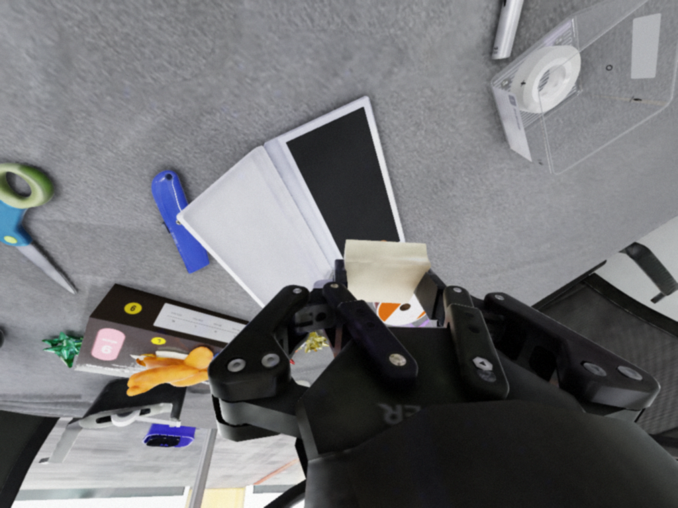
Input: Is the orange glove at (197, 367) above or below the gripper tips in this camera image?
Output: below
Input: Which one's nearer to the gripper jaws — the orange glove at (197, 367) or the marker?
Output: the marker
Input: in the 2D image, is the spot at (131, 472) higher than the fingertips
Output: no
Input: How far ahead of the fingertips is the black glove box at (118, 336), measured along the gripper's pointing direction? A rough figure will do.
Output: about 0.11 m
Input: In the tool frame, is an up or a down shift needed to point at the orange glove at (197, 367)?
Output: down
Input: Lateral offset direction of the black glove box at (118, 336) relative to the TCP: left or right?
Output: left
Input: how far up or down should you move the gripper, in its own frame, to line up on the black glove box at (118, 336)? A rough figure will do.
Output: down 0.14 m
